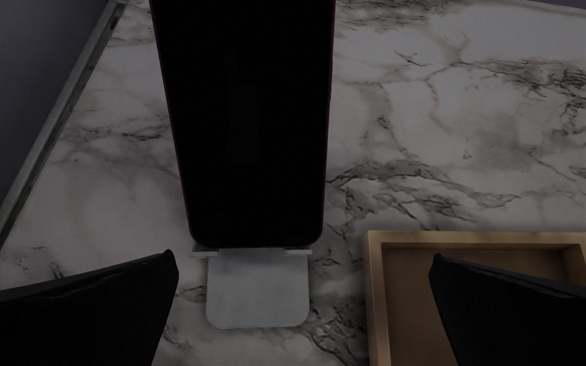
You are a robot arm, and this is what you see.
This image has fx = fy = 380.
Sighting down the gripper, is the black phone at <232, 102> within 2 in of that line? Yes or no?

Yes.

How far to go forward till I'm level with the black phone at <232, 102>? (in inches) No need to be exact. Digits only.

3

If the gripper moves 6 in in the direction it points, is it still short of the phone stand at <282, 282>, or not? Yes or no?

No.

Identify whether the point at <273, 180> is left or right of the gripper in the image.

left

